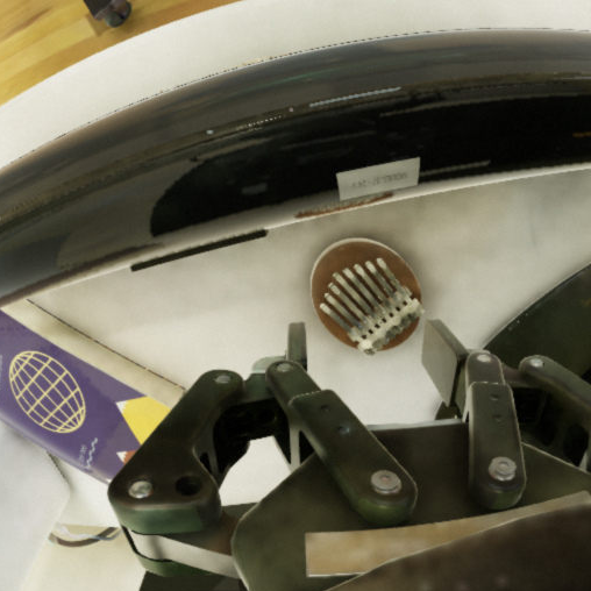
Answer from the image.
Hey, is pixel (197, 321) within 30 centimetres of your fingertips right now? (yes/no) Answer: Yes
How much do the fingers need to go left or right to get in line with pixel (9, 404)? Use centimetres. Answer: Left 23.5 centimetres
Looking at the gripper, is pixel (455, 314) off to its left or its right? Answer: Right
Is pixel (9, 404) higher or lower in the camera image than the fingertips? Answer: Lower
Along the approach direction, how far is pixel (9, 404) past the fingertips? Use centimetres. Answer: About 3.3 centimetres
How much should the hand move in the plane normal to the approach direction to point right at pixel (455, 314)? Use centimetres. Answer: Right 6.6 centimetres, then down 1.0 centimetres
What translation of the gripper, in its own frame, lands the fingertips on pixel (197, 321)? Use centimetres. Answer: Left 8.8 centimetres, then down 1.5 centimetres, then forward 5.8 centimetres
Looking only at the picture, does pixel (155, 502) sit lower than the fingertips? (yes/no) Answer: Yes
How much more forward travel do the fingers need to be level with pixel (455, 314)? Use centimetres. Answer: About 5.4 centimetres
